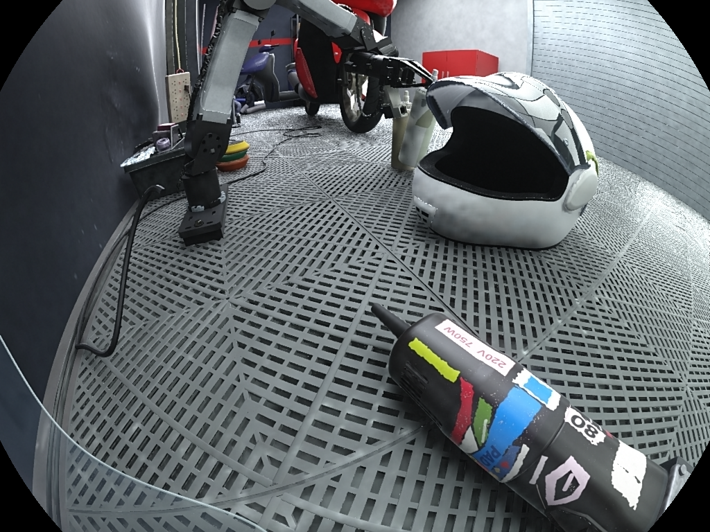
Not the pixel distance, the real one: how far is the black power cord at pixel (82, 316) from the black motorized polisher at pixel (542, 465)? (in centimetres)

46.6cm

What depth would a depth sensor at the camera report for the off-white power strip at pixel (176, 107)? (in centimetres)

81.1cm

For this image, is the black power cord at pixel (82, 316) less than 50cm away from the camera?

yes

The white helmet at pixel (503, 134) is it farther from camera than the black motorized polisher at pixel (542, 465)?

yes

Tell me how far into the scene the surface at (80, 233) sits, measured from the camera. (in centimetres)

30.0cm

